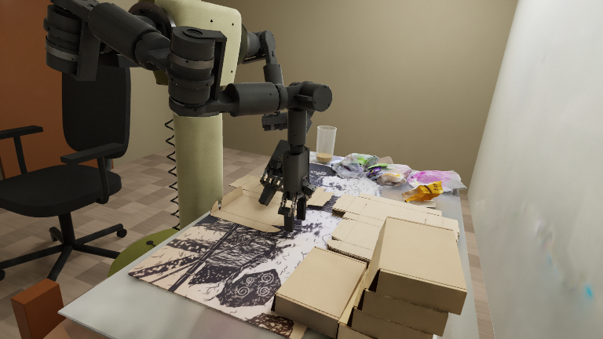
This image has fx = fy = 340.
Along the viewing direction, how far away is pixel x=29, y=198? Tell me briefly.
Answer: Pixel x=29, y=198 sits 1.47 metres from the camera.
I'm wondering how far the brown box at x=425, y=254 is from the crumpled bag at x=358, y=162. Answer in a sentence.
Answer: As the crow flies, the crumpled bag at x=358, y=162 to the brown box at x=425, y=254 is 0.79 metres.
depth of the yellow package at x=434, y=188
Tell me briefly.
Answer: The depth of the yellow package at x=434, y=188 is 1.12 metres.
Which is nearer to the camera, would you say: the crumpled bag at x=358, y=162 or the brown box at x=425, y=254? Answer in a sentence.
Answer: Of the crumpled bag at x=358, y=162 and the brown box at x=425, y=254, the lower depth value goes to the brown box.
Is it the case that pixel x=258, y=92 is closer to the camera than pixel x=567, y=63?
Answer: yes
